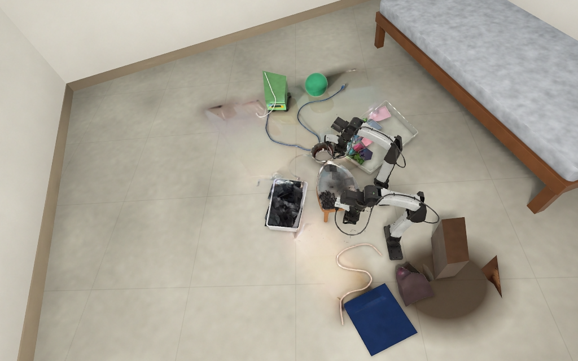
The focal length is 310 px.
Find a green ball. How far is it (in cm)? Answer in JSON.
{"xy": [318, 82], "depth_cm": 236.7}
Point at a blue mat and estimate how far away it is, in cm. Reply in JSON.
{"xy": [381, 322], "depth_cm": 150.6}
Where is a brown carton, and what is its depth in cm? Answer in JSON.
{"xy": [447, 252], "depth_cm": 144.4}
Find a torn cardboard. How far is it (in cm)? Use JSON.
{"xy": [490, 271], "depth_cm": 157.8}
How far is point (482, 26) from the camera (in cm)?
210.3
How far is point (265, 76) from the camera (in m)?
2.565
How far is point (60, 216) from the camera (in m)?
2.144
